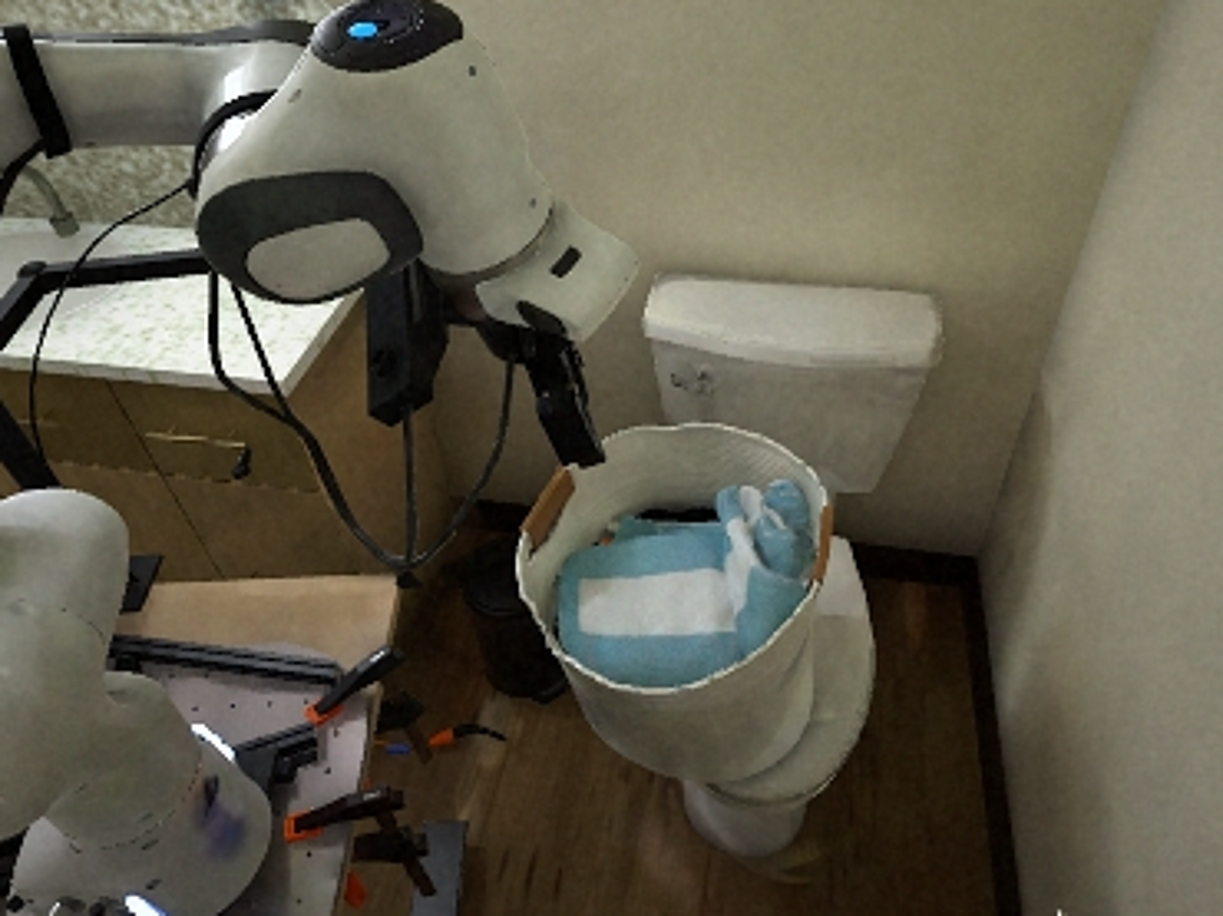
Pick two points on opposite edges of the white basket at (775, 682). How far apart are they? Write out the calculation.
Physical size ~ 47.5 cm
Opposite edges: (647, 766), (688, 423)
Apparent size = sqrt((688 - 647)**2 + (766 - 423)**2) = 345 px
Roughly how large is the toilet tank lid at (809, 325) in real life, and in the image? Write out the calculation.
Physical size ~ 48.2 cm
Opposite edges: (645, 312), (941, 336)
Apparent size = sqrt((941 - 645)**2 + (336 - 312)**2) = 297 px
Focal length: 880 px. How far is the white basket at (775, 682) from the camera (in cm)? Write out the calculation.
Distance from the camera = focal length * physical size / apparent size = 880 * 47.5 / 345 = 121.2 cm
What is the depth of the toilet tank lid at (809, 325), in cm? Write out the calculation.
Distance from the camera = focal length * physical size / apparent size = 880 * 48.2 / 297 = 142.8 cm
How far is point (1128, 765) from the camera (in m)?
1.058
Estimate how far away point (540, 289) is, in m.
0.496
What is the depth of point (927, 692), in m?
1.811
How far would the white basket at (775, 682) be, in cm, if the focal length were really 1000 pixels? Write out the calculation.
Distance from the camera = focal length * physical size / apparent size = 1000 * 47.5 / 345 = 137.7 cm
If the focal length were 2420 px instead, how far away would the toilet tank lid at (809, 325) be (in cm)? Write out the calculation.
Distance from the camera = focal length * physical size / apparent size = 2420 * 48.2 / 297 = 392.7 cm
